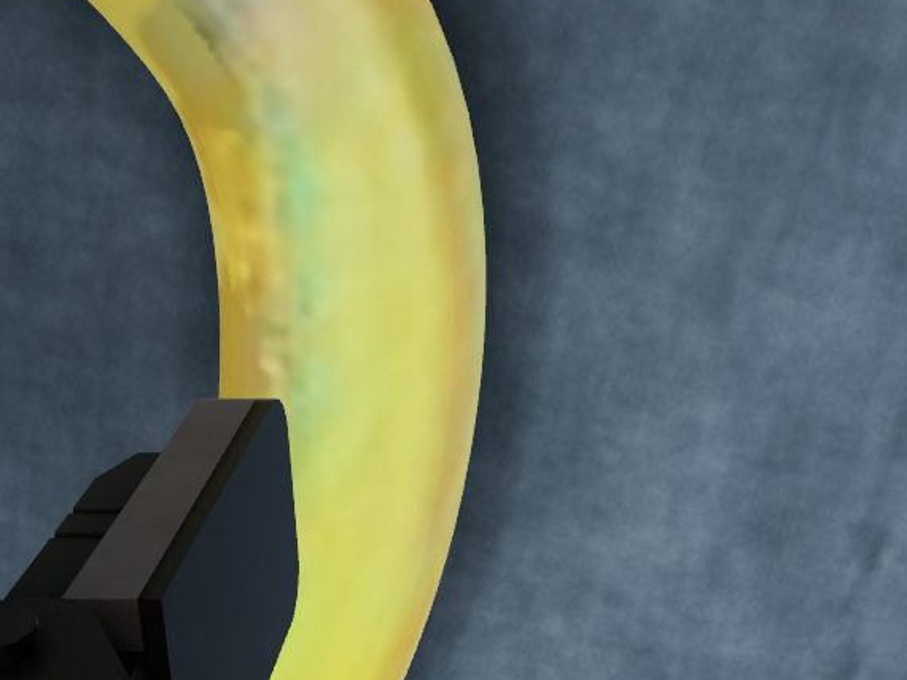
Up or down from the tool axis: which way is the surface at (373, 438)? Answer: down
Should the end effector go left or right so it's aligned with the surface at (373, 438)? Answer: left
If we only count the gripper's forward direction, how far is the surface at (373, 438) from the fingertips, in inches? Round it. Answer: 3 in
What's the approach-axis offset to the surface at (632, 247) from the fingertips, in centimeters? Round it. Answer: 11 cm
